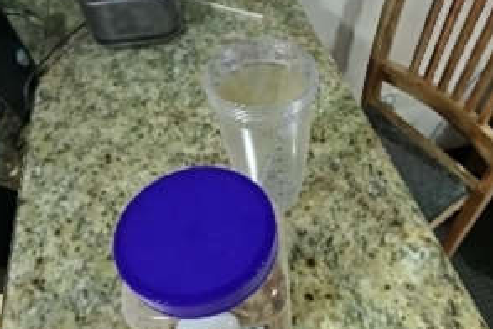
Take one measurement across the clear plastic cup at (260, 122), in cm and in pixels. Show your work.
Real size: about 9.3 cm
Endpoints: (216, 116), (310, 130)
Size in the image = sqrt((310 - 216)^2 + (130 - 116)^2) = 95 px
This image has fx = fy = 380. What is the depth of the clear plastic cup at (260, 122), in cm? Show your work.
Distance = focal length * real size / size in the image = 380 * 9.3 / 95 = 37.2 cm
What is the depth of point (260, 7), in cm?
75.8
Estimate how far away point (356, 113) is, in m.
0.579
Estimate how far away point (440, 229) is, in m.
1.584
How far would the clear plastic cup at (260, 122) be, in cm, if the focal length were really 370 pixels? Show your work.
Distance = focal length * real size / size in the image = 370 * 9.3 / 95 = 36.2 cm
